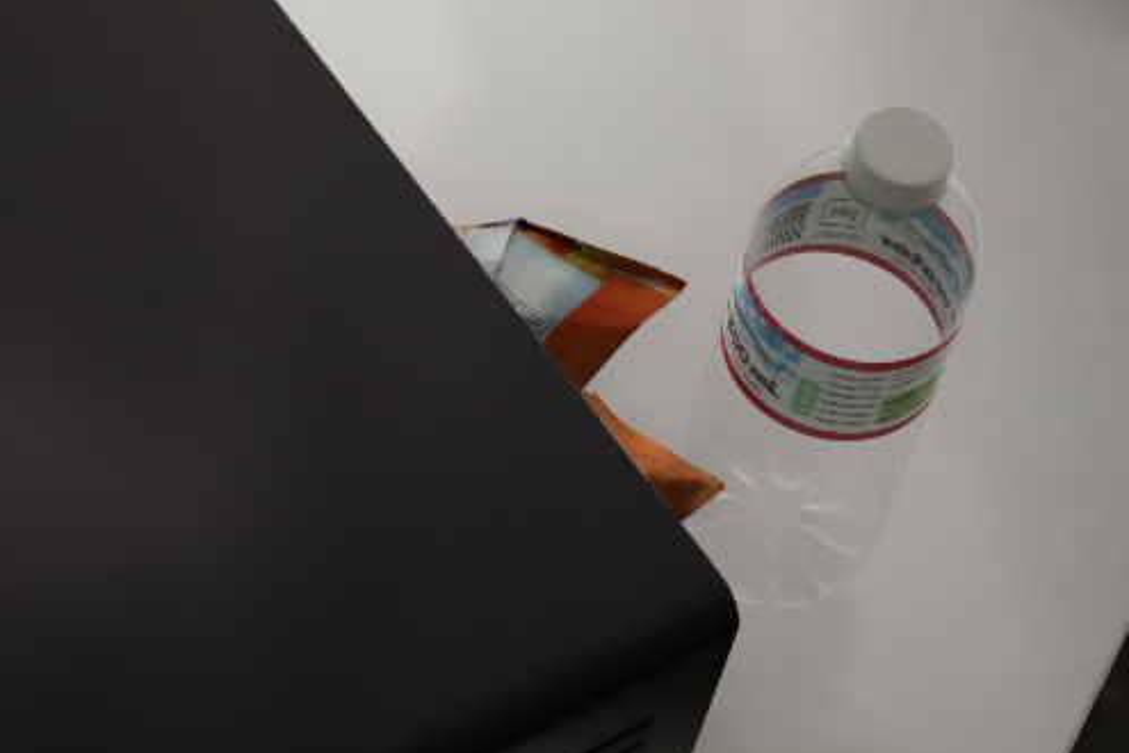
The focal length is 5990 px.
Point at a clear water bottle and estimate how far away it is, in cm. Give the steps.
Position in the image: (790, 464)
Edge pixels: (714, 339), (928, 416)
Apparent size = sqrt((928 - 714)^2 + (416 - 339)^2) = 227 px
True size ≈ 6.2 cm
Depth = focal length * true size / apparent size = 5990 * 6.2 / 227 = 163.6 cm
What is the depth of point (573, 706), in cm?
147.0
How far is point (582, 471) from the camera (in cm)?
149.9
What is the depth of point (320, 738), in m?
1.451
